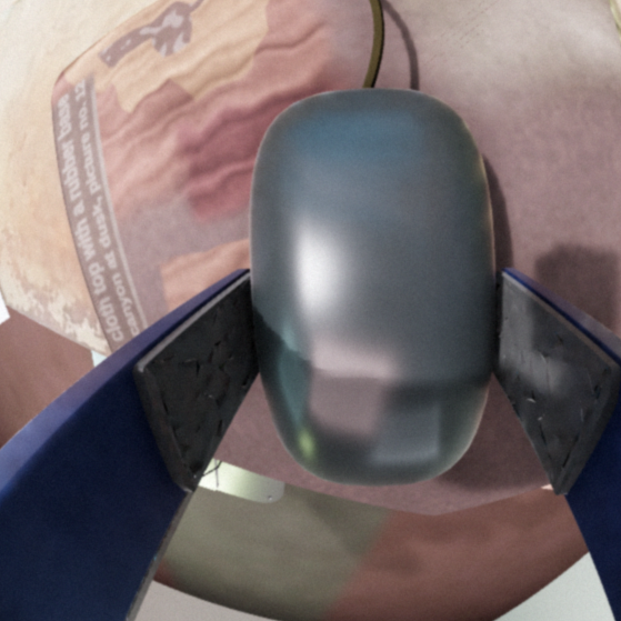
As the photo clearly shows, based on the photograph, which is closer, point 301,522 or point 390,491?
point 390,491

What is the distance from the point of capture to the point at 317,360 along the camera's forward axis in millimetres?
61

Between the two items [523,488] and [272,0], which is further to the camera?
[523,488]

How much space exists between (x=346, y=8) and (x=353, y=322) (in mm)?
95

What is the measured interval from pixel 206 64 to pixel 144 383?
100mm

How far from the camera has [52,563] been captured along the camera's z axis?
0.069 ft

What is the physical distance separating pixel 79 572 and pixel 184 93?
4.76 inches

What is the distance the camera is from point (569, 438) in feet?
0.123

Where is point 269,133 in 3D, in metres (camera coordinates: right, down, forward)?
(-0.010, -0.038, 0.066)

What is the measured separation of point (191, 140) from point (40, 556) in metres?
0.110

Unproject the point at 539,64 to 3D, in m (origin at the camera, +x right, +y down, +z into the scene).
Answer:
(0.066, -0.078, 0.066)

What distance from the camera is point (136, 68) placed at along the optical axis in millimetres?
88

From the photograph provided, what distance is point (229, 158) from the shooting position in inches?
3.79

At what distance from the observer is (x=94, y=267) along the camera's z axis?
0.120m

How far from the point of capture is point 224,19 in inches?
3.10

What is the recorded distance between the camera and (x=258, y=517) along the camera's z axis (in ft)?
4.492

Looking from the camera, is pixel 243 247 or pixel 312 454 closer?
pixel 312 454

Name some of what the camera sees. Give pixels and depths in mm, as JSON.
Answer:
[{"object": "black computer mouse", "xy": [339, 173], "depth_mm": 57}]
